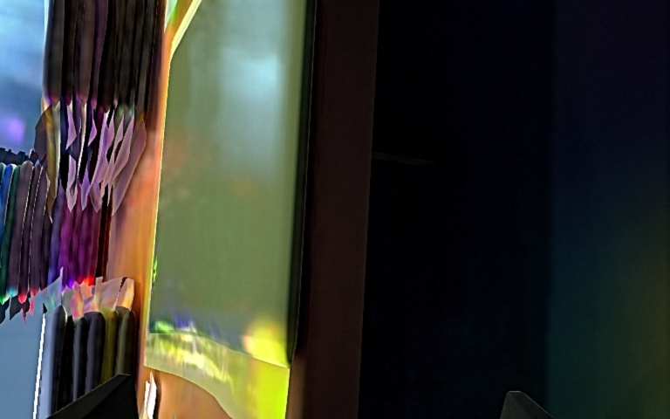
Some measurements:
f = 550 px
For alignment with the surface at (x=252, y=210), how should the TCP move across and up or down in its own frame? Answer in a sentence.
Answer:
To center the surface at (x=252, y=210) on the tool axis, the gripper moves 4.2 centimetres to the left and 2.9 centimetres down.
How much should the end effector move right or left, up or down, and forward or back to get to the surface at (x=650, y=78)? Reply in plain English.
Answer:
21.4 centimetres to the right, 0.1 centimetres up and 31.9 centimetres forward in the hand's frame.
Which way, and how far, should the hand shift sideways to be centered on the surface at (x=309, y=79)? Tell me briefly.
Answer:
Just about 1.4 centimetres to the left.
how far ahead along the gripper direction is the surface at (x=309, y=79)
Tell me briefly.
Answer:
Approx. 15.0 centimetres.
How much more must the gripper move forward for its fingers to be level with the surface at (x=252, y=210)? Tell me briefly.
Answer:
Looks like 15.2 centimetres.
